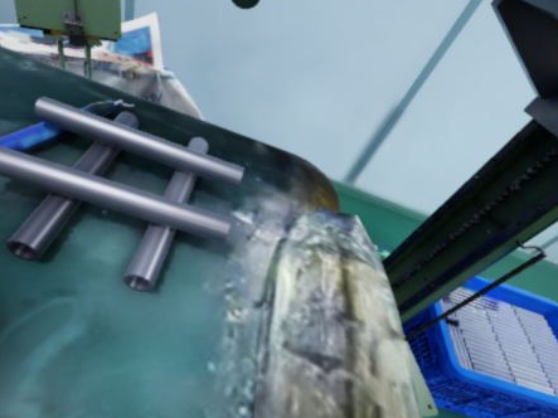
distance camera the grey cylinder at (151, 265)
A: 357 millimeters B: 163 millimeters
B
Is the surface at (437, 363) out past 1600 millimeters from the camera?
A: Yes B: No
B
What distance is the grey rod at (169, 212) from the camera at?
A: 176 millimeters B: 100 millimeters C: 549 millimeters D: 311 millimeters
A
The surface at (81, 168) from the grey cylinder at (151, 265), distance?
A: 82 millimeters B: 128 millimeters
A
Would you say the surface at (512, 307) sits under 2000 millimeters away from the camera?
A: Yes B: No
A
